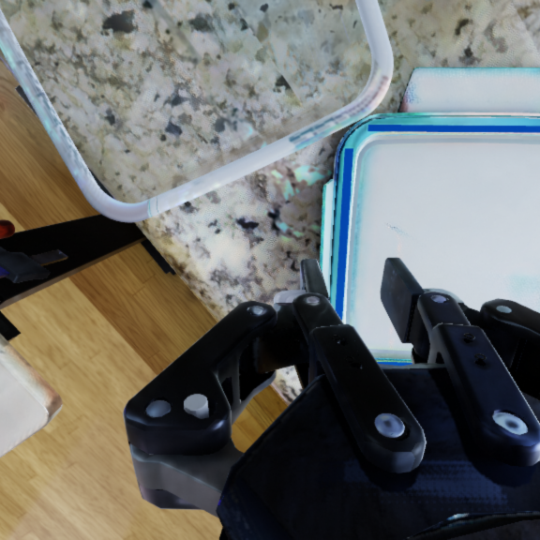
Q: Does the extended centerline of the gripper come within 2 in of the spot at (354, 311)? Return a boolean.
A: false
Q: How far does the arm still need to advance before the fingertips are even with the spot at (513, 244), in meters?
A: Looks like 0.082 m.
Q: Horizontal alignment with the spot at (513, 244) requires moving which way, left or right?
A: right
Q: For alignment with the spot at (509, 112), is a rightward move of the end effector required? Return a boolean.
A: true
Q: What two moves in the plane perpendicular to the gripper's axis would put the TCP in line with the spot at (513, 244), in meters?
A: The alignment correction needed for the spot at (513, 244) in the gripper's own frame is 0.125 m to the right and 0.015 m down.
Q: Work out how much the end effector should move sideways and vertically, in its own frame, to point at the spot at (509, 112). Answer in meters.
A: Go 0.108 m to the right and 0.066 m up.
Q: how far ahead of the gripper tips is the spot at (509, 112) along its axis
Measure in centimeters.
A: Looks like 9.6 cm.
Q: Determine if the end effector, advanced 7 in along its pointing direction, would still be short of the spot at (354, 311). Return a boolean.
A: false
